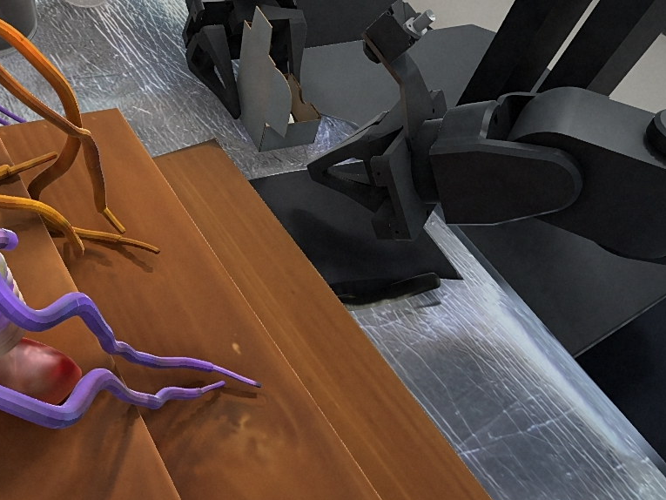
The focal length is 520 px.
### Tell me which of the surface at (353, 425) and the surface at (153, 415) is more distant from the lens.
surface at (353, 425)

### Depth-wise, which is further back, the surface at (441, 261) or the surface at (319, 89)?
surface at (319, 89)

### Which is at a greater distance from the camera, the surface at (232, 314) or the surface at (232, 455)?
surface at (232, 314)

### From this vantage point, how far off is the surface at (211, 275)? (Unit: inches) Leave out the unit.
10

### How far from the surface at (211, 275) is the surface at (319, 89)? (Unit: inches) Leave out the unit.
24

